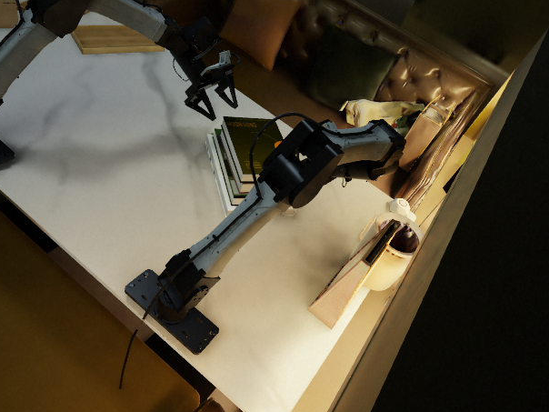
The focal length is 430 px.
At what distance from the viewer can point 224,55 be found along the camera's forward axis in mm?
1055

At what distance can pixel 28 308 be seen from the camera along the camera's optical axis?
1091mm

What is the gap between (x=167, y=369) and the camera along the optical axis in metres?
1.101

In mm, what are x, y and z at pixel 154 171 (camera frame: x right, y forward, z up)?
(-311, 1115, 90)

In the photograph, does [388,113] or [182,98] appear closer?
[182,98]

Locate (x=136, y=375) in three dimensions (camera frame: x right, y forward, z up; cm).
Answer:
(-33.9, 106.5, -41.6)

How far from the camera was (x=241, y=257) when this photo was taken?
1019 millimetres

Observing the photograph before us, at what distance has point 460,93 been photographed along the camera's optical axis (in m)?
1.987

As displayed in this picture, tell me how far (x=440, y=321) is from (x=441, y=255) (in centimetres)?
12.2

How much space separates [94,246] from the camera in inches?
36.26

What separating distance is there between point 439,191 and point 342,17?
3.404 feet

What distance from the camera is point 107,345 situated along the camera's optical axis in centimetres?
109.1

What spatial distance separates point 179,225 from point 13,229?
0.547 meters

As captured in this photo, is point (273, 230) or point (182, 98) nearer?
point (273, 230)

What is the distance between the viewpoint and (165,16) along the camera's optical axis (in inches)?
40.18

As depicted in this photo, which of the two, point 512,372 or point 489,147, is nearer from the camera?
point 512,372

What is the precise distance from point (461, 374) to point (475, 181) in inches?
15.92
